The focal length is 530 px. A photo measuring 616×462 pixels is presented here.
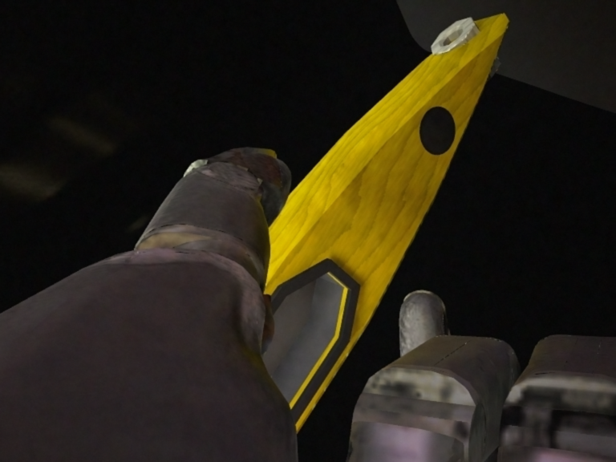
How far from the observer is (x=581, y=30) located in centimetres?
39.3

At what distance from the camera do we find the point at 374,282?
16.2 centimetres

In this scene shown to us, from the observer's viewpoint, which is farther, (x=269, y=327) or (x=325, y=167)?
(x=325, y=167)

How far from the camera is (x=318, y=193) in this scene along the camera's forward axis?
15.2 centimetres

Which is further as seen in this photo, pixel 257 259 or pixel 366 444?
pixel 257 259

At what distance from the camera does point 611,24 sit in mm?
364

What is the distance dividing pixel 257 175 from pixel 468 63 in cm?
9.3

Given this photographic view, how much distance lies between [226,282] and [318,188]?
0.085m

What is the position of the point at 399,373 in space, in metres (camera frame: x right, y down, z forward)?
(0.012, 0.019, 0.070)

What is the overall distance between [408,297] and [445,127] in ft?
0.179

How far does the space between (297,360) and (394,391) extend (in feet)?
0.318

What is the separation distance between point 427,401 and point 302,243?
0.083 metres

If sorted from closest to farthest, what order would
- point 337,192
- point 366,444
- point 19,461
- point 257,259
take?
point 19,461 < point 366,444 < point 257,259 < point 337,192

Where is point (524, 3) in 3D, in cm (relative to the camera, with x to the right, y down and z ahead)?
(17.4, -18.3, 42.7)

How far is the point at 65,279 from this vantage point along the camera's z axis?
63 mm

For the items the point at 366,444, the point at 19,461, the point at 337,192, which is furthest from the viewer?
the point at 337,192

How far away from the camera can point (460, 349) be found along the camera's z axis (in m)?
0.084

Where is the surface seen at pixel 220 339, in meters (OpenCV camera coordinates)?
(-0.010, 0.013, 0.061)

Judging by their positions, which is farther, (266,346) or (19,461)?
(266,346)

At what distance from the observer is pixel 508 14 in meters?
0.454

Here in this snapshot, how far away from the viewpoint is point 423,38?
0.624 m

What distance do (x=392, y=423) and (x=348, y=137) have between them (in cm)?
11.3

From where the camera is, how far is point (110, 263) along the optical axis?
67 millimetres
